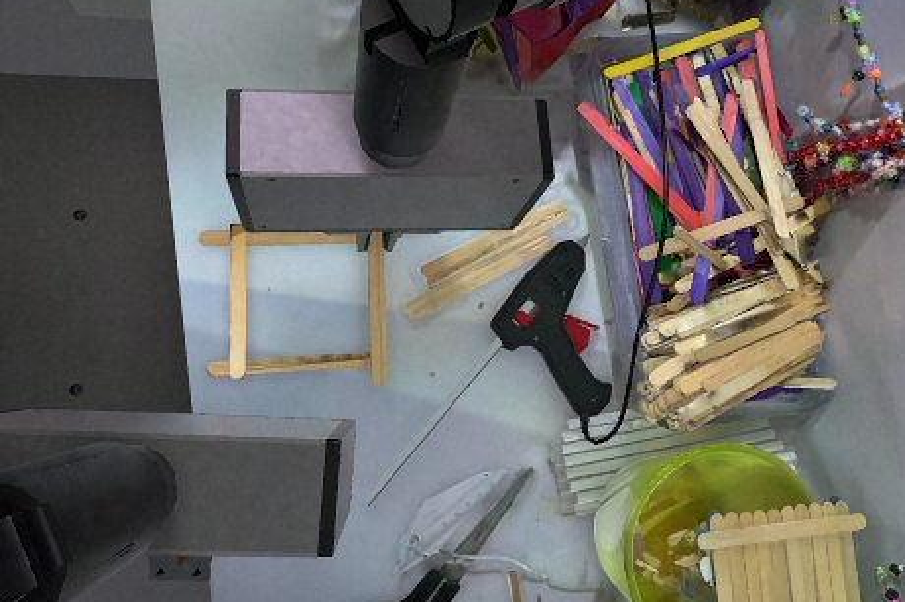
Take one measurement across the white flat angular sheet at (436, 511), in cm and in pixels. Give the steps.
Physical size ~ 3.0 cm
Opposite edges: (424, 501), (456, 528)
Size in the image = sqrt((456 - 424)**2 + (528 - 501)**2) = 42 px
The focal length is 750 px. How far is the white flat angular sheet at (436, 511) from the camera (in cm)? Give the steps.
Distance = focal length * physical size / size in the image = 750 * 3.0 / 42 = 53.6 cm
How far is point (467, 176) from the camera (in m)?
0.359
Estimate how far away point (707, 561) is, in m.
0.476
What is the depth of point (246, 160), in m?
0.337
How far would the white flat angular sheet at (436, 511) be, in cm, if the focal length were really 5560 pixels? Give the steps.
Distance = focal length * physical size / size in the image = 5560 * 3.0 / 42 = 397.1 cm
